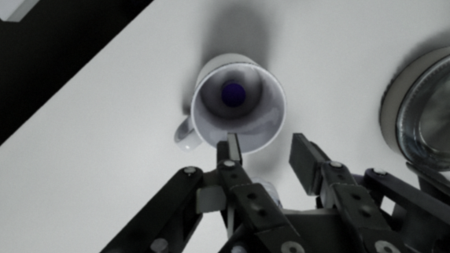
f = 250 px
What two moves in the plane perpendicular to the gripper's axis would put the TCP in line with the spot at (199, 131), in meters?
0.047 m left, 0.014 m down
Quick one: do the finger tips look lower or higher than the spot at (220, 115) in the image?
lower
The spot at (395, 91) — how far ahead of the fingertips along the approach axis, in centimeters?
14.9 cm
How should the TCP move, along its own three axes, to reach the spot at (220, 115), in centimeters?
2.5 cm left, 3.1 cm down, 15.8 cm forward
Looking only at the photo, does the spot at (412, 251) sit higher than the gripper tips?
no
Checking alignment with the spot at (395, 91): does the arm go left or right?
right
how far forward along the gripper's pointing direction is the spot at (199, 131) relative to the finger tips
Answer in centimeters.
6.5 cm
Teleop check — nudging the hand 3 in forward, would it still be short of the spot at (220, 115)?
yes
